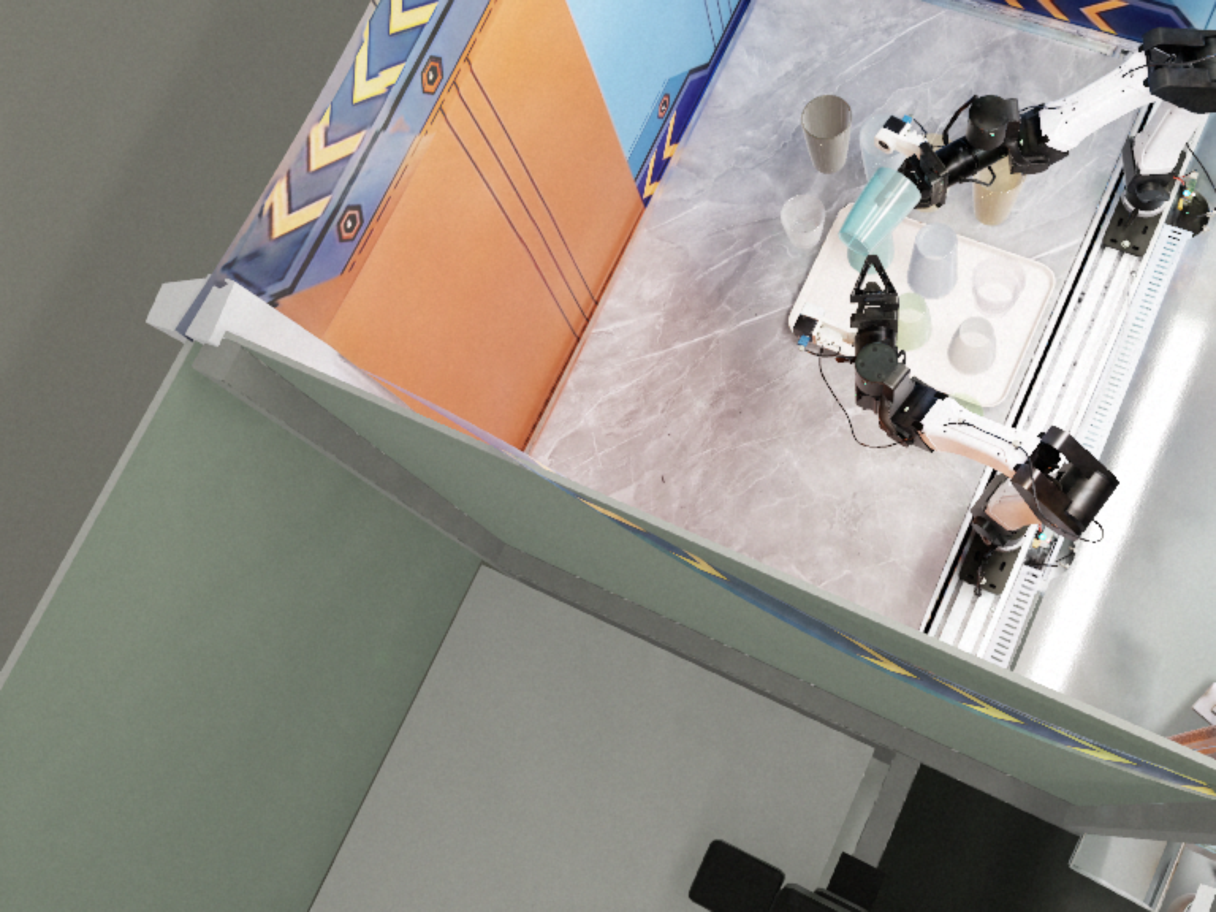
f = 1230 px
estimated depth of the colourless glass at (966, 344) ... 6 feet
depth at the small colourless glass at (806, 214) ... 7 feet
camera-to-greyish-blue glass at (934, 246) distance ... 6 feet
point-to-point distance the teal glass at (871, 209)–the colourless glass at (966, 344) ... 1 foot
